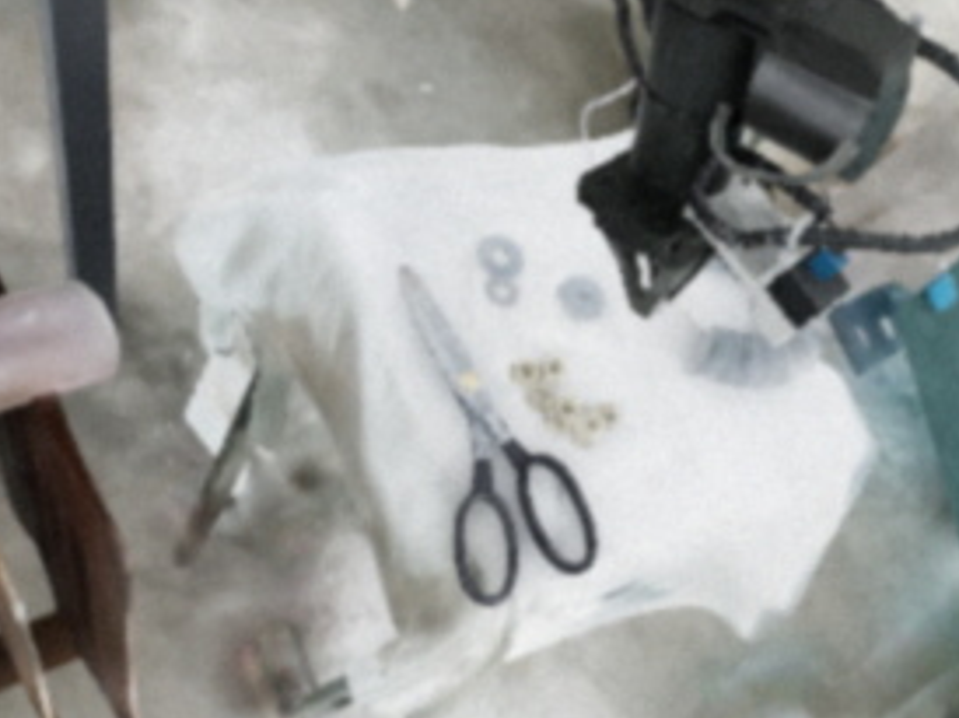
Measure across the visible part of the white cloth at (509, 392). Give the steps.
True size ≈ 36.0 cm
Edges: (365, 151), (641, 612)
Size in the image = sqrt((641 - 365)^2 + (612 - 151)^2) = 537 px
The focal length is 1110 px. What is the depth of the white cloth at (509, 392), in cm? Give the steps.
Depth = focal length * true size / size in the image = 1110 * 36.0 / 537 = 74.4 cm
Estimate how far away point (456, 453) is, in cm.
69.0
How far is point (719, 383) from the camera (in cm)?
78.2
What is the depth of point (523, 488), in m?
0.679
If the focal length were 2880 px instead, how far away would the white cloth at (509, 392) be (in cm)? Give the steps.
Depth = focal length * true size / size in the image = 2880 * 36.0 / 537 = 193.1 cm
